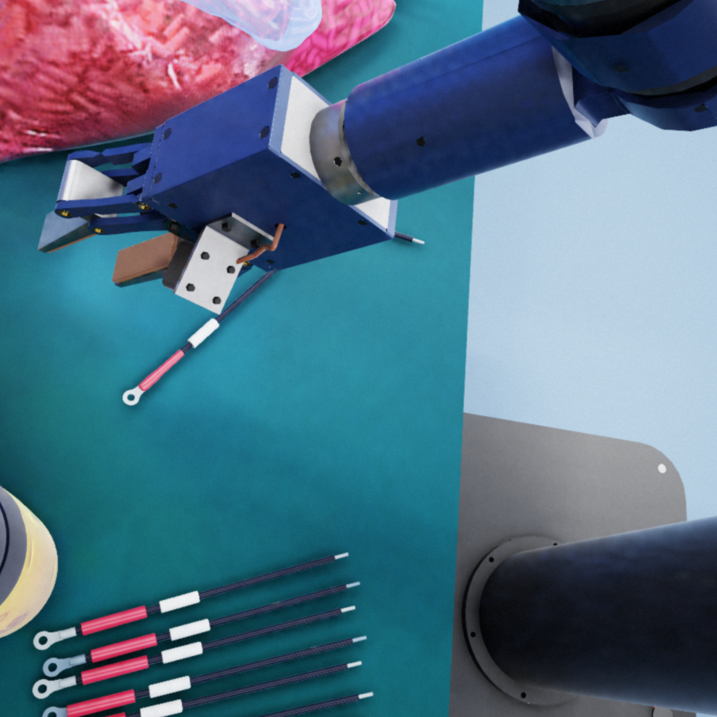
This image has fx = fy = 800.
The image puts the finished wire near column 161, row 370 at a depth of 55.4 cm.
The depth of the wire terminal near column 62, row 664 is 48.5 cm.
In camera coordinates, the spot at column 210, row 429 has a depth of 55.8 cm.
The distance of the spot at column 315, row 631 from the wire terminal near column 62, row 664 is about 15.9 cm.
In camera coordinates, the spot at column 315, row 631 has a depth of 53.5 cm.
